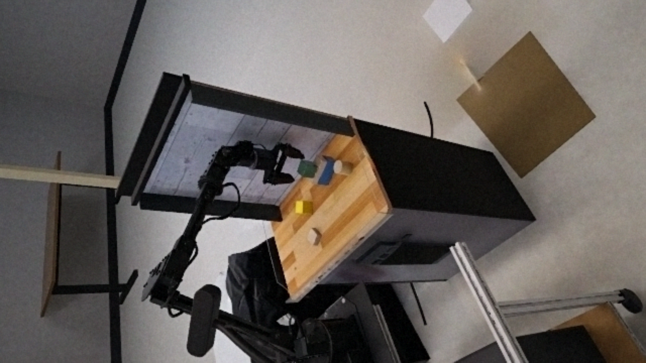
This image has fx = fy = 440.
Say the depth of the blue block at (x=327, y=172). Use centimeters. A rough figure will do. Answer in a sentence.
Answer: Relative to the camera, the blue block at (x=327, y=172) sits at a depth of 99 centimeters.
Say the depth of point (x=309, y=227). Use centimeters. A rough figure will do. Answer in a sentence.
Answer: Relative to the camera, point (x=309, y=227) sits at a depth of 106 centimeters.
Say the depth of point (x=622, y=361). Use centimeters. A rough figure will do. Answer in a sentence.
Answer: Relative to the camera, point (x=622, y=361) sits at a depth of 84 centimeters.
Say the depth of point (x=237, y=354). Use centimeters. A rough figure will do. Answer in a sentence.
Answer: Relative to the camera, point (x=237, y=354) sits at a depth of 136 centimeters.
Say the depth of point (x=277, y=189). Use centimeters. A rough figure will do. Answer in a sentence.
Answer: Relative to the camera, point (x=277, y=189) sits at a depth of 112 centimeters.
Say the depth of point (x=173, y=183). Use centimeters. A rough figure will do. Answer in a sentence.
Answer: Relative to the camera, point (x=173, y=183) sits at a depth of 98 centimeters.
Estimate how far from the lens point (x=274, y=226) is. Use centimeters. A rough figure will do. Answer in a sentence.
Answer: Seen from the camera, point (x=274, y=226) lies at a depth of 120 centimeters.
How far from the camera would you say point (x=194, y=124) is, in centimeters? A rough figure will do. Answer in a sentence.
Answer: The distance between the lens and point (x=194, y=124) is 86 centimeters.
